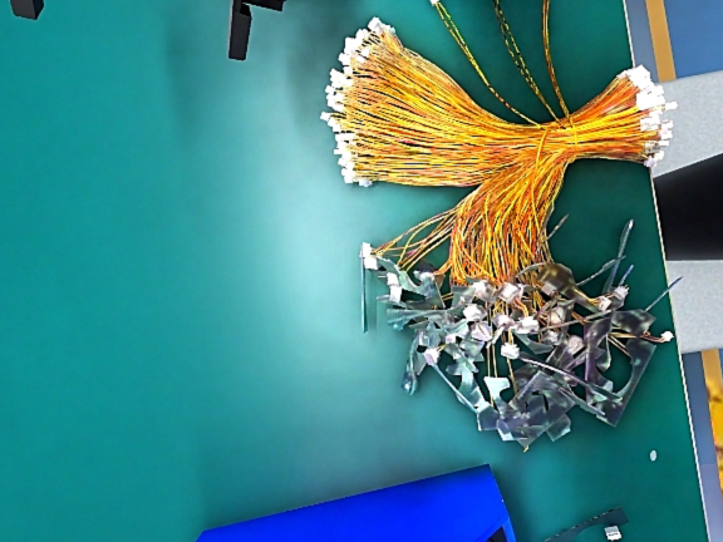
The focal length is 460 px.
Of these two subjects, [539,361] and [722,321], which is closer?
[539,361]

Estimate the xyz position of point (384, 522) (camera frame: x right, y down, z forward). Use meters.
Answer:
(0.012, 0.129, 0.233)

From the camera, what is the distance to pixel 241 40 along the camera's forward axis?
7.84 inches

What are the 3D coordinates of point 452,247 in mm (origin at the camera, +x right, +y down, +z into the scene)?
(47, -12, 234)

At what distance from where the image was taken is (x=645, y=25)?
1.02 meters

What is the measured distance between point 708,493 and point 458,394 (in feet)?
3.76

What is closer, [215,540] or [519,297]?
[519,297]

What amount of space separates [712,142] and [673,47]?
0.38m

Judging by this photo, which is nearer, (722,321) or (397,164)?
(397,164)

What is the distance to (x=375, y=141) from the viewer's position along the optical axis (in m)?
0.26

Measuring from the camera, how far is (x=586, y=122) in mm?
230

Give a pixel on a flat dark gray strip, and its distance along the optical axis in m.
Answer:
[608, 518], 0.256 m

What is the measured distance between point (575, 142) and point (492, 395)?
0.14 m

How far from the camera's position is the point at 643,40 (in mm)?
1019

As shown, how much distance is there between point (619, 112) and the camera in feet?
0.75

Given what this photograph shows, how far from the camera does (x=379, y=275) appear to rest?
0.853 feet

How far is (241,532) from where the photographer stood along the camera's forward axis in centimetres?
26.7

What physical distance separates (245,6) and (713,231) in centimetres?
53.5
